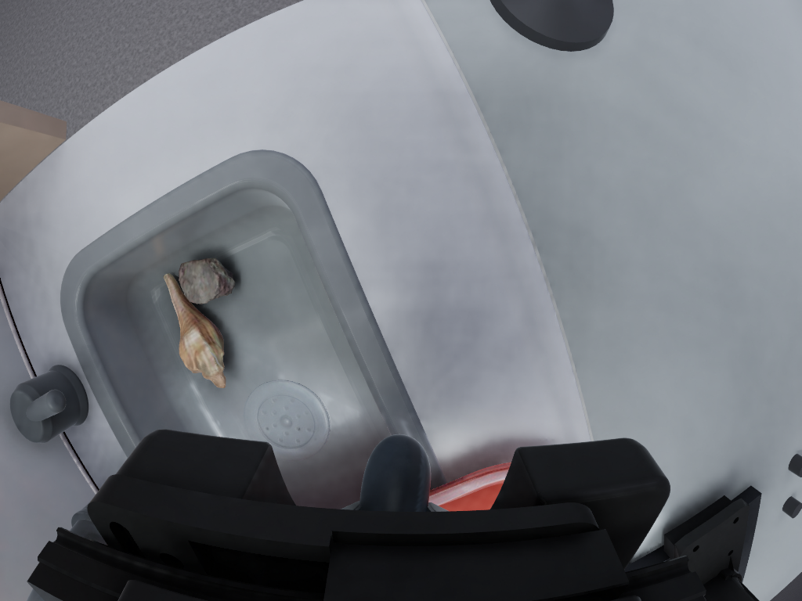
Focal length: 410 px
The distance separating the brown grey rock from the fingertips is 0.17 m.
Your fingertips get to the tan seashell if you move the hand 0.12 m left, 0.02 m up and 0.10 m forward.
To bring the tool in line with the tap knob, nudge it left.
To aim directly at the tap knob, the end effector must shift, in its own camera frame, up.
